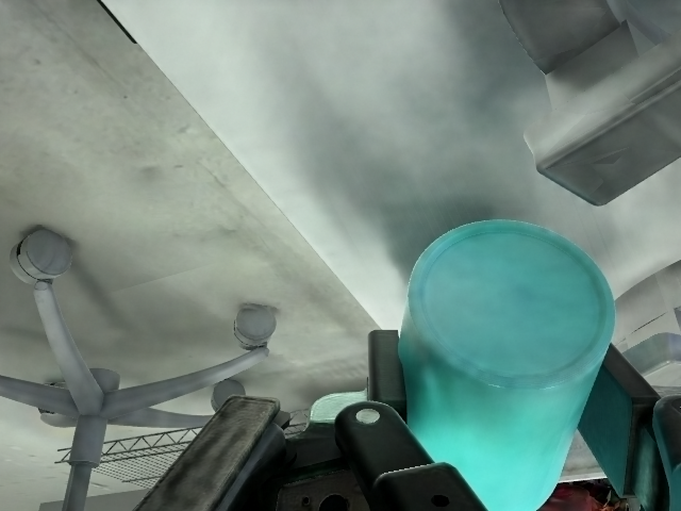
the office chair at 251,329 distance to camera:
111.9 centimeters.
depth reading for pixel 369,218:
15.7 centimeters.
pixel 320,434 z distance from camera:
12.1 centimeters.
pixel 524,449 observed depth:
13.4 centimeters.
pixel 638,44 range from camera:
9.4 centimeters.
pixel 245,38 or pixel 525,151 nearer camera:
Pixel 245,38.
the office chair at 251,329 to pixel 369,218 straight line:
98.3 centimeters.
